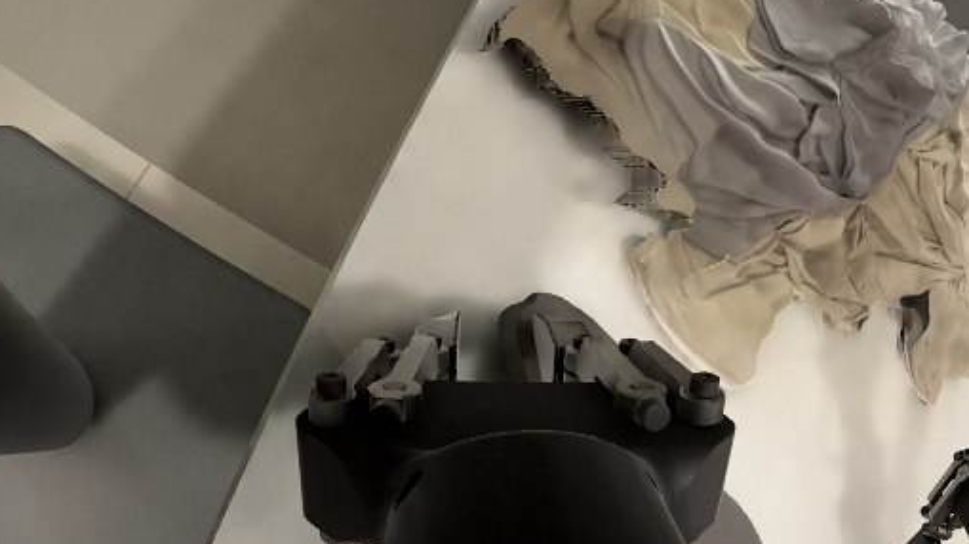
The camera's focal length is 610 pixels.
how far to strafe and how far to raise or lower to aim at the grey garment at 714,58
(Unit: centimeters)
13.3 cm to the right, then 12.1 cm up.
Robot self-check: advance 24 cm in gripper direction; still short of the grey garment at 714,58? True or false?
False.
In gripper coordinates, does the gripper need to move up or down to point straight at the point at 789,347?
Down.
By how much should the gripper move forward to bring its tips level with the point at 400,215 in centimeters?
1.2 cm.
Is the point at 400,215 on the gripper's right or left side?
Left.
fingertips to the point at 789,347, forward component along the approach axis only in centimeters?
9.7 cm.
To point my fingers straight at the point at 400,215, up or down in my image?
Up.
